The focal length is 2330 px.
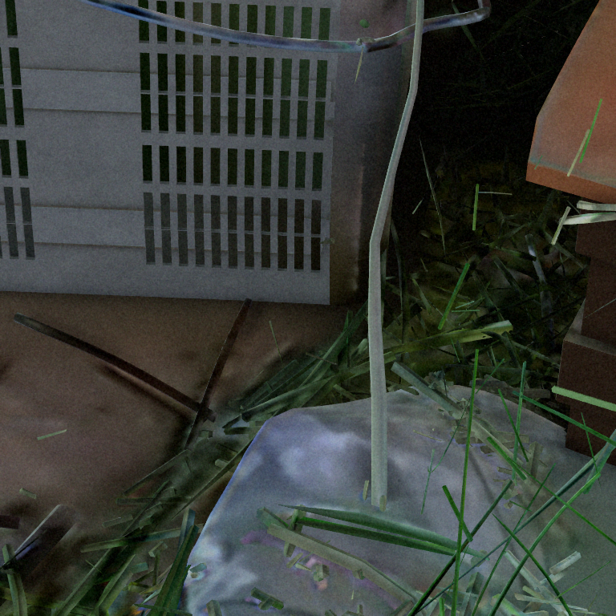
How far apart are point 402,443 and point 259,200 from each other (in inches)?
9.60

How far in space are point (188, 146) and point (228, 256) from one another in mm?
100

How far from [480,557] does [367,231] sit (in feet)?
1.06

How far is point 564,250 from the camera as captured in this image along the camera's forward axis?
62.97 inches

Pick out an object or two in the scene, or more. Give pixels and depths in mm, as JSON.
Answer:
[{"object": "white plastic crate", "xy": [73, 154], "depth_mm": 1482}]

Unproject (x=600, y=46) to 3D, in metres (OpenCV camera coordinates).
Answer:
(0.164, -0.147, 1.302)

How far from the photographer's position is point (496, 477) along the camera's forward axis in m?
1.33

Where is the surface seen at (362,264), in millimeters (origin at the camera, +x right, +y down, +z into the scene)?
(36, -29, 1545)

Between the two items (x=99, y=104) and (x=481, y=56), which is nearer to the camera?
(x=99, y=104)

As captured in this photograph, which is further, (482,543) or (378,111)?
(378,111)

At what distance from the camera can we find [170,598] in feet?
4.07

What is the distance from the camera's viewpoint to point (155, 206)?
151.2cm

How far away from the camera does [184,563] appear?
1256 mm

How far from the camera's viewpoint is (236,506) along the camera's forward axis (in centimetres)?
131.0

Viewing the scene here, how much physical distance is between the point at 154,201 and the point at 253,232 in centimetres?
6.9

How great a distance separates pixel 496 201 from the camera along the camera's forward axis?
162.7 cm

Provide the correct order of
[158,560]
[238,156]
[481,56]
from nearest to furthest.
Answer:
[158,560], [238,156], [481,56]

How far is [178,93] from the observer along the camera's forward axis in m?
1.44
